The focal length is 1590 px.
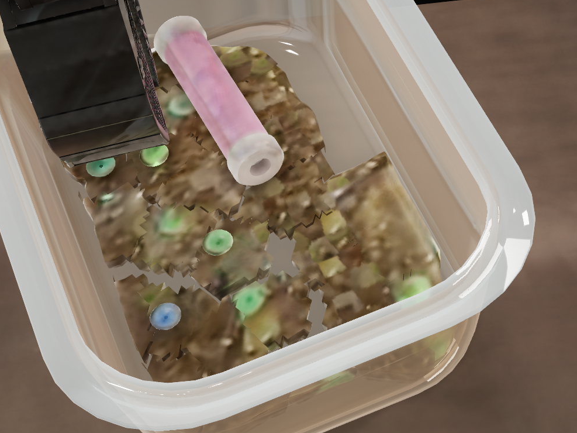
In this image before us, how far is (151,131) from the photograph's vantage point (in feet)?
1.24

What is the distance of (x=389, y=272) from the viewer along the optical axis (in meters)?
0.39

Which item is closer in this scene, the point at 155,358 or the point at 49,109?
the point at 49,109

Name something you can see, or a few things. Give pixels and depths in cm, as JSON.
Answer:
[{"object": "small pink thread spool", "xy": [251, 141], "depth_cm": 40.3}]

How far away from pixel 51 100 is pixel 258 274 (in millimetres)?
74

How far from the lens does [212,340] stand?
0.39 metres

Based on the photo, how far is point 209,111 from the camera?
41.5 centimetres

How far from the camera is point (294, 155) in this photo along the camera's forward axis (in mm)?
417

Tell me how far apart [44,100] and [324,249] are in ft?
0.27

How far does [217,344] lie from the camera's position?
385 millimetres

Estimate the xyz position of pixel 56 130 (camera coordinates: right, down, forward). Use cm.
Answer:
(-5.3, -2.0, 36.4)

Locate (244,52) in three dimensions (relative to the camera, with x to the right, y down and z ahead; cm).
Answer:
(-1.2, -4.5, 44.2)

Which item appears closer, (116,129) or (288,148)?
(116,129)

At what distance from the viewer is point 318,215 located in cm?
40.4

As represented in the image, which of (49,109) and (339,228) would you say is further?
(339,228)

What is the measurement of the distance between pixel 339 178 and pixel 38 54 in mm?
97

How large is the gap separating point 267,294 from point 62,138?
0.07 meters

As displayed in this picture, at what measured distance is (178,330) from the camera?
1.278ft
